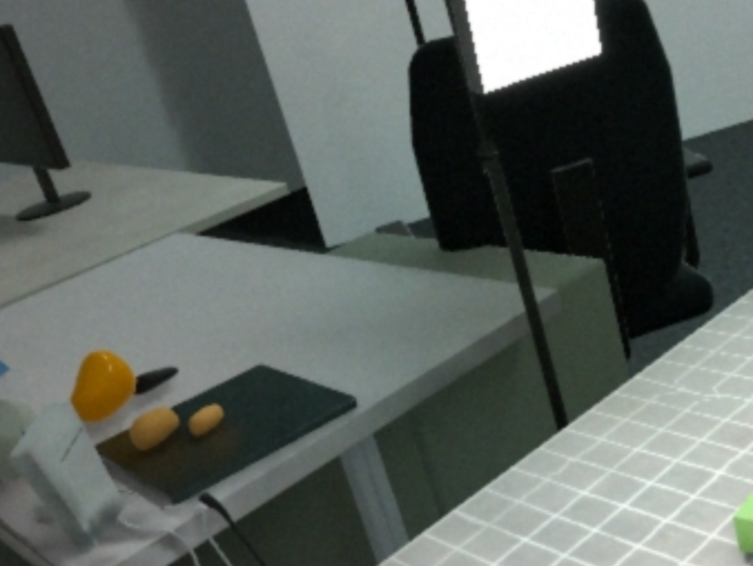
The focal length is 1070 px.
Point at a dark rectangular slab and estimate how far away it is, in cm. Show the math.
Position in the image: (170, 471)
Edges: (131, 477), (318, 383)
Span in pixels = sqrt((318 - 131)^2 + (477 - 383)^2) = 209 px
Actual span ≈ 24.6 cm
Depth = focal length * actual span / span in pixels = 1070 * 24.6 / 209 = 125.9 cm
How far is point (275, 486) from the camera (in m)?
1.210
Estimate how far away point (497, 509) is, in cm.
97.5
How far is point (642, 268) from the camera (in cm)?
194.0
